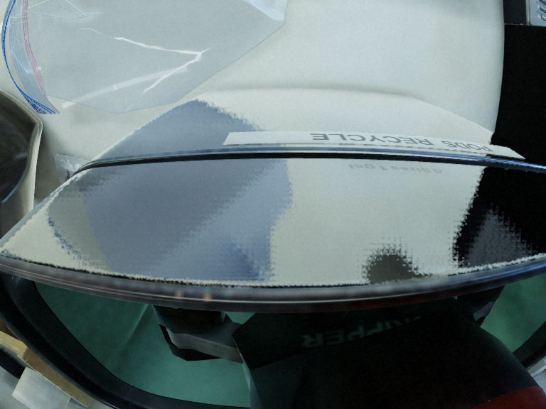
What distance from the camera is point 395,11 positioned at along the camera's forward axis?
0.166 m

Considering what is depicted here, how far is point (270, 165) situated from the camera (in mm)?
61

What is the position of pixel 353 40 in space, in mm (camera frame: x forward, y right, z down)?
(185, 68, -139)

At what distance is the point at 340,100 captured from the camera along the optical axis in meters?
0.146

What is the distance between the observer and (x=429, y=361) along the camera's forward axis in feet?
0.111

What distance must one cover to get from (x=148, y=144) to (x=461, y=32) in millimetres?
279

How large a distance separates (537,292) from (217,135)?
0.174 meters

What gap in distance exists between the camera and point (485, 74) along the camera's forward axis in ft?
0.606

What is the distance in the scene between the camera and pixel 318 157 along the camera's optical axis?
6.6 cm

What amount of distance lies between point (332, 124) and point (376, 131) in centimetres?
1.6

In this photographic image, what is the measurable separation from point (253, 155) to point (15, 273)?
0.201 ft

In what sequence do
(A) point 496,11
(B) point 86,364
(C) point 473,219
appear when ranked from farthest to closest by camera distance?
(A) point 496,11, (B) point 86,364, (C) point 473,219

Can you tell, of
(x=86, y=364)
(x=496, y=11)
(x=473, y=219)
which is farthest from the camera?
(x=496, y=11)

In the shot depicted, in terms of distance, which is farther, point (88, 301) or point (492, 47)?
point (492, 47)

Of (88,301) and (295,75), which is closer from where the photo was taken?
(88,301)

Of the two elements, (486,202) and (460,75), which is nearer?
(486,202)

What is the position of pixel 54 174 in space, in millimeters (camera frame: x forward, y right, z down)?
(253, -280, -39)

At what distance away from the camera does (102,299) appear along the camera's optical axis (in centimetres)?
9.0

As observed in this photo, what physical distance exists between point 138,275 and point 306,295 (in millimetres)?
22

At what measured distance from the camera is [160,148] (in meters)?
0.075

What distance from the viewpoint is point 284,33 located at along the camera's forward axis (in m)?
0.185

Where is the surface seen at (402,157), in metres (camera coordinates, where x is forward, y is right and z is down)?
(0.066, 0.036, -0.013)
